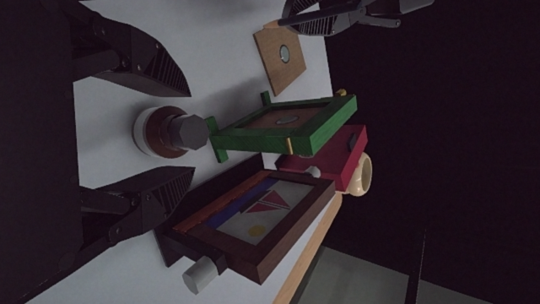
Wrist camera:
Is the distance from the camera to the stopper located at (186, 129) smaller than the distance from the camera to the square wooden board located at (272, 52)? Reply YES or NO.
YES.
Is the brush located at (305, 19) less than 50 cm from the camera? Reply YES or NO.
YES.
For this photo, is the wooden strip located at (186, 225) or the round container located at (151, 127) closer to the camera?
The round container.
